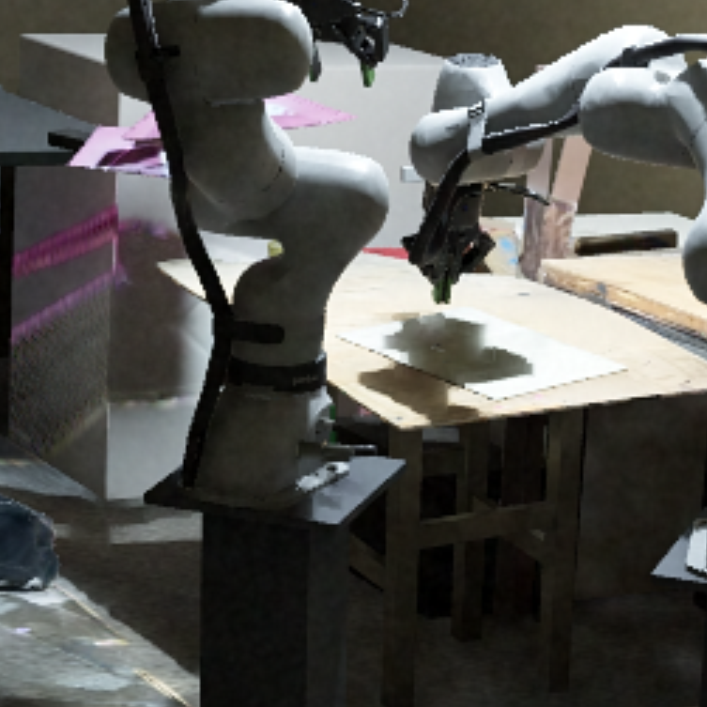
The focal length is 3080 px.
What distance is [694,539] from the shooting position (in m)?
3.44

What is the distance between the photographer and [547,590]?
429.3 centimetres

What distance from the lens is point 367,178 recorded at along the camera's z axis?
138.12 inches

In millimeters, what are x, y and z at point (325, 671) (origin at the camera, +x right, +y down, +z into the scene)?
(-34, 381, 3674)

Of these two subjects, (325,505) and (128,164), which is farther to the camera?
(128,164)

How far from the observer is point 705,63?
3515mm

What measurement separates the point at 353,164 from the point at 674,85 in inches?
14.87

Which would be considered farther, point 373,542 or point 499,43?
point 499,43

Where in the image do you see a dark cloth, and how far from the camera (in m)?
(15, 545), 4.686 m

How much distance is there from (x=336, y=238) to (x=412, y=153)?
43.8cm

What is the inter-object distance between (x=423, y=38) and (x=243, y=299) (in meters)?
2.27

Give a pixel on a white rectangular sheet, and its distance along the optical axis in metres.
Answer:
(494, 367), 4.079 metres

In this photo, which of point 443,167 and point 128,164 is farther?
point 128,164

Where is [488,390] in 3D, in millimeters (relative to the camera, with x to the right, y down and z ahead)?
(175, 47, 3987)

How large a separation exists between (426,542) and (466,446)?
322 mm

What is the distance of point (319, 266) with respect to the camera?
3536mm

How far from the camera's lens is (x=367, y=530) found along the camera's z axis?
189.17 inches

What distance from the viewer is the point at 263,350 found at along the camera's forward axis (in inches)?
140.74

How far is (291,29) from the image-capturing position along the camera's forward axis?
3226 mm
